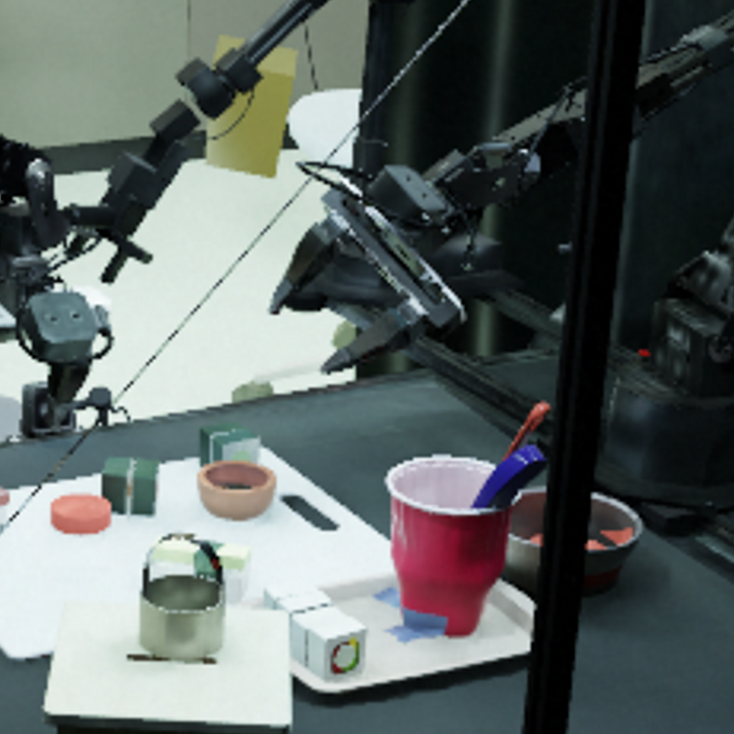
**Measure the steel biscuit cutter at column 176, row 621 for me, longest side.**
0.08 m.

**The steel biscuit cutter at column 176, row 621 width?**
0.06 m.

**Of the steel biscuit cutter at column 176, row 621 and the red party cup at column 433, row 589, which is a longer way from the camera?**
The red party cup.

